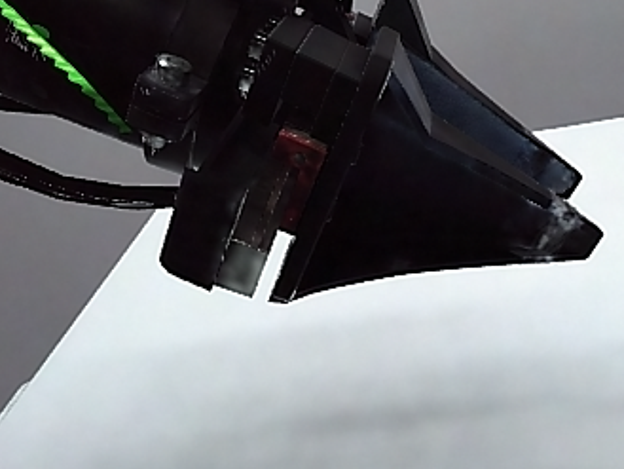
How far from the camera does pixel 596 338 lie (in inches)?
10.79

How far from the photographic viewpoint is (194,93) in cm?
15.3

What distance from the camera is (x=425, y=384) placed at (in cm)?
28.4

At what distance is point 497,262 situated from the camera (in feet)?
0.579

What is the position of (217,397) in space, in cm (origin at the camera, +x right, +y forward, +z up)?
(-3.5, 32.1, -7.1)

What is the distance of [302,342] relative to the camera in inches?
13.28

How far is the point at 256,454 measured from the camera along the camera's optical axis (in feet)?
0.922

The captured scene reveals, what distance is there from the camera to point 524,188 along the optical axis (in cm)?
16.5

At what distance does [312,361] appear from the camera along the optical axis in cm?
32.2

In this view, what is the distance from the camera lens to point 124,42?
0.162m
